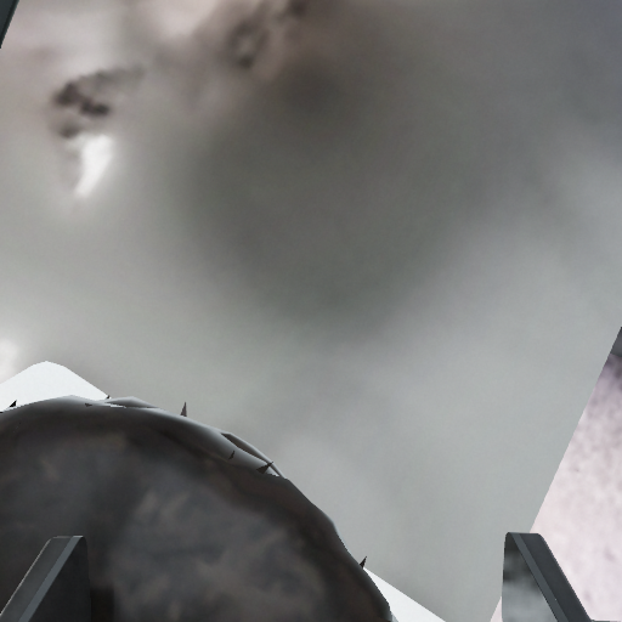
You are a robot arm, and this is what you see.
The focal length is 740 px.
[request] Quick one: depth of pixel x=142, y=559?
[reply] 197 millimetres.
[request] Pixel x=306, y=592 or pixel x=89, y=604: which one is nearer the camera?
[reply] Pixel x=89, y=604.
[request] Which lies at a shorter distance from the camera: pixel x=145, y=488 or pixel x=414, y=615?
[reply] Pixel x=145, y=488.
[request] Pixel x=220, y=620 from pixel x=306, y=592, distance?
[reply] 24 millimetres.
[request] Report the depth value at pixel x=220, y=620.
[reply] 194 millimetres.
[request] How far is pixel x=142, y=559 away from pixel x=145, y=488?
[reply] 18 millimetres.
